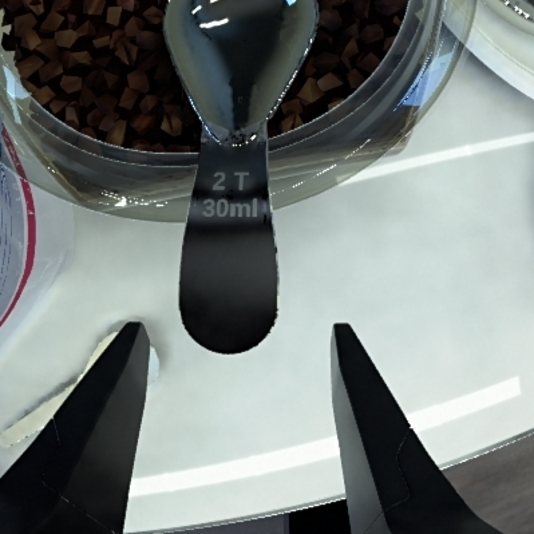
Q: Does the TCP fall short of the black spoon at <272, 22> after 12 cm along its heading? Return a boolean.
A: False
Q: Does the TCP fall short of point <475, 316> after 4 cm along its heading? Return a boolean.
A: True
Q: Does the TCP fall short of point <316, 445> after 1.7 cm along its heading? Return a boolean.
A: True
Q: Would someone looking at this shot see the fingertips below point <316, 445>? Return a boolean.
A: False
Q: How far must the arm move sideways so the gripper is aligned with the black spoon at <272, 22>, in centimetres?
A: 0.8 to the right
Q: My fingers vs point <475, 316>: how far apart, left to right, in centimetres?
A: 12.4 to the right
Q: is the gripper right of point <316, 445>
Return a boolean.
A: False
